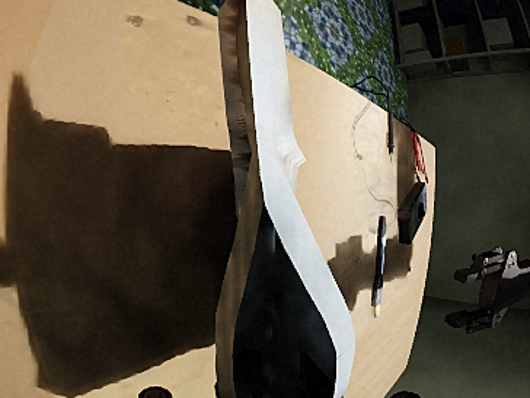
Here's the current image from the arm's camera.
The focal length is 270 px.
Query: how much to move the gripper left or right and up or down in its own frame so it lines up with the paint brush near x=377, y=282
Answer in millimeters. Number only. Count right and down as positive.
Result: (138, 102)
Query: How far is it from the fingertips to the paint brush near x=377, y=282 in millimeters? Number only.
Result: 341
